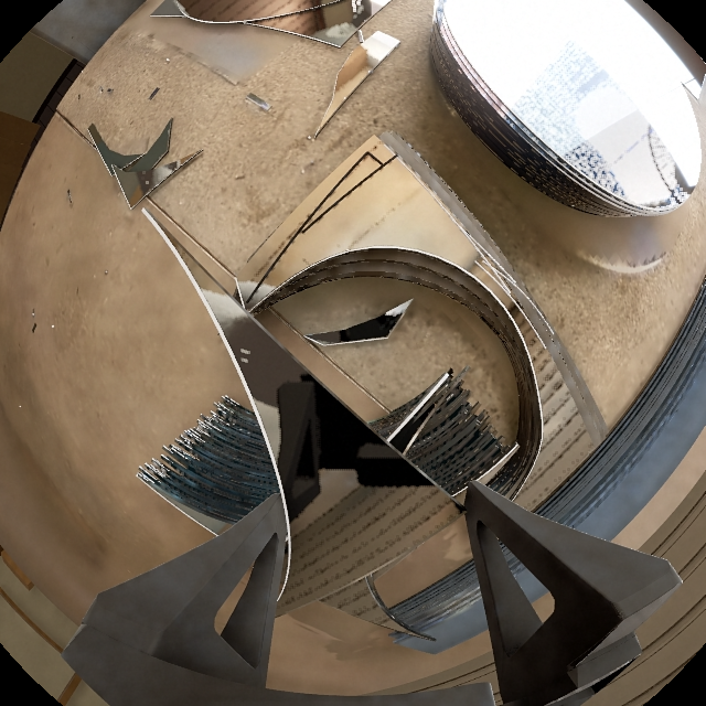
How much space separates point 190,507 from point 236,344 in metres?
0.125

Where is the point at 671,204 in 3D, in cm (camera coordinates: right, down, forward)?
(28.6, -13.3, 15.4)

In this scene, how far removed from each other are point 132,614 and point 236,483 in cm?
16.4

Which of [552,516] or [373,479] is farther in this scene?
[552,516]

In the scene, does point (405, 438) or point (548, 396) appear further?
point (548, 396)

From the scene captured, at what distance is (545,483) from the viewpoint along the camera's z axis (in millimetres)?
248

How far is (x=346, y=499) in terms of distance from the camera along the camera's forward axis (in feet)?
0.328

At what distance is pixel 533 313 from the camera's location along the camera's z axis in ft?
0.725

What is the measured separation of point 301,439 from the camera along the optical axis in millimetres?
96

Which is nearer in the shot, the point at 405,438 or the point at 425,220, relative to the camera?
the point at 405,438

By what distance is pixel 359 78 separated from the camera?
0.212 m

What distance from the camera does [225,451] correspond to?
0.705 feet

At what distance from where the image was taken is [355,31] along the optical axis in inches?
7.75

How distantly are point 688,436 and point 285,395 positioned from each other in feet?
1.460

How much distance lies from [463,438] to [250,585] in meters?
0.137

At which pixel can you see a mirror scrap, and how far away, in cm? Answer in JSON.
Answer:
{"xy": [378, 50], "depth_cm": 20.2}

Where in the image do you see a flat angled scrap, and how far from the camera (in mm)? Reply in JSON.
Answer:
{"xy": [114, 157], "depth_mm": 235}

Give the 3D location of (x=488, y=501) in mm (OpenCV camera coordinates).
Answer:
(40, 44, 81)

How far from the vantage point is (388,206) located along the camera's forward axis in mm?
207
